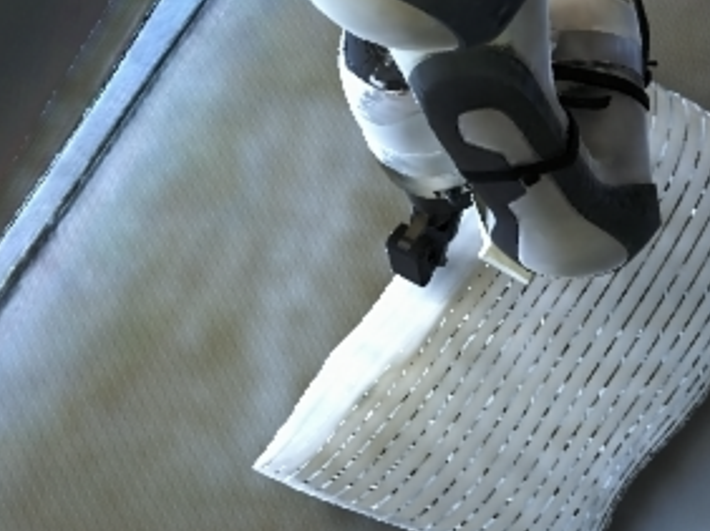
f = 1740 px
**Compare pixel (446, 162) with pixel (137, 479): which one is closer to the camera?**
pixel (446, 162)

**What's the camera's distance to pixel (144, 262)?**
4.6 feet

**Find the depth of pixel (192, 174).**
4.6 feet

**Work out how far pixel (180, 71) is from the camera's viewpoint.**
4.7 feet

